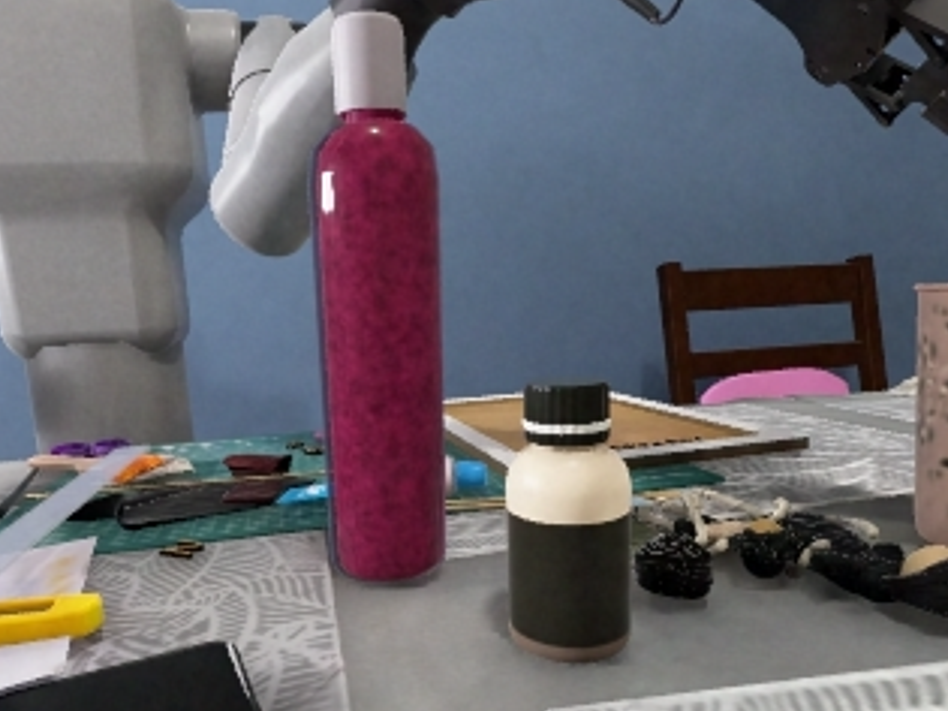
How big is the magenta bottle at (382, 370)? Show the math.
Actual span ≈ 19.3 cm
Endpoints: (369, 108), (393, 580)
Span in pixels = √((393 - 369)² + (580 - 108)²) = 473 px
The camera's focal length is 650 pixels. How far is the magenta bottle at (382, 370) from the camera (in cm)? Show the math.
Depth = focal length · actual span / span in pixels = 650 · 19.3 / 473 = 26.5 cm
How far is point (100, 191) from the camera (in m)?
0.661
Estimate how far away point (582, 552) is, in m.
0.213
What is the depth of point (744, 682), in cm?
20.8
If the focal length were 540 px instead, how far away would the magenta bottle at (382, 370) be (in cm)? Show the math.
Depth = focal length · actual span / span in pixels = 540 · 19.3 / 473 = 22.0 cm
